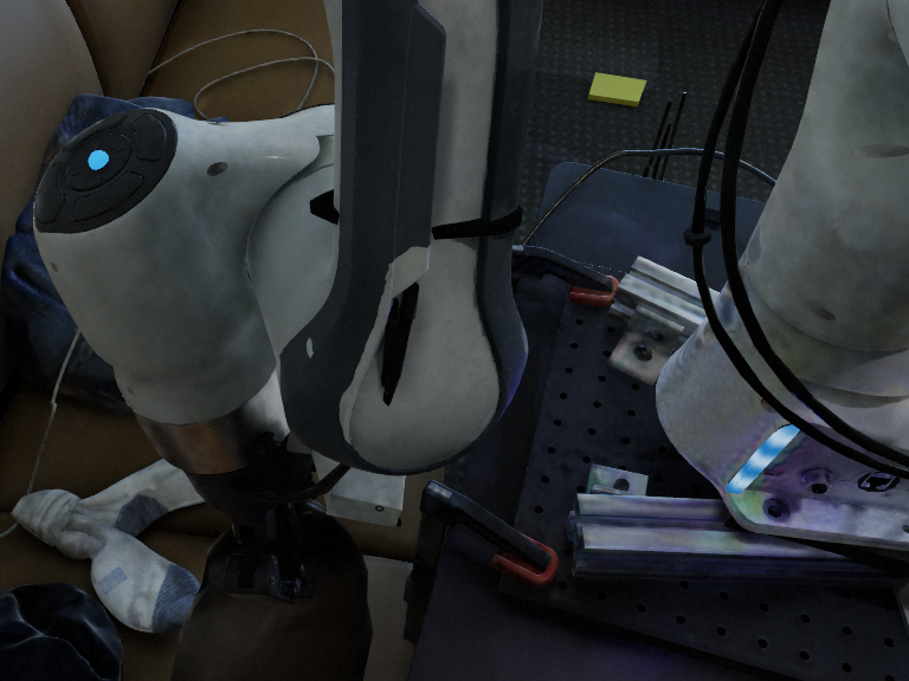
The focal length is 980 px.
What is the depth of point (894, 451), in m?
0.462
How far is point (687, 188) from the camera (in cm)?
90.0
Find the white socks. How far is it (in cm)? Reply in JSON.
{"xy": [127, 568], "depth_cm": 96.8}
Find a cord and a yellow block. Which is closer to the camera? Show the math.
Cord: pixel (670, 150), depth ≈ 85.9 cm
Yellow block: pixel (621, 89), depth ≈ 209.8 cm
Comparison: 85.9 < 209.8
Closer: cord
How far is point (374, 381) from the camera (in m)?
0.361
